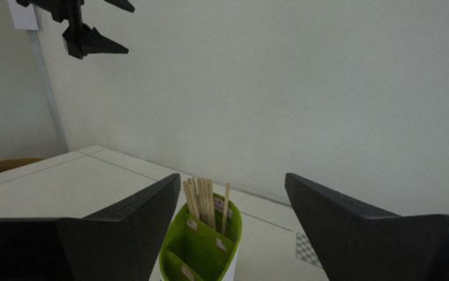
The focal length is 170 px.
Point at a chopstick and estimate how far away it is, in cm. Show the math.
Location: (192, 194)
Endpoints: (189, 183), (198, 219)
Apparent span = √((198 - 189)² + (219 - 183)²) = 37 px
Real span ≈ 6.4 cm
Depth = focal length × real span / apparent span = 170 × 6.4 / 37 = 29.4 cm
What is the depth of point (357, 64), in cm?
37.1
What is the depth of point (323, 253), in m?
0.075
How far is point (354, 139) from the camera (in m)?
0.414
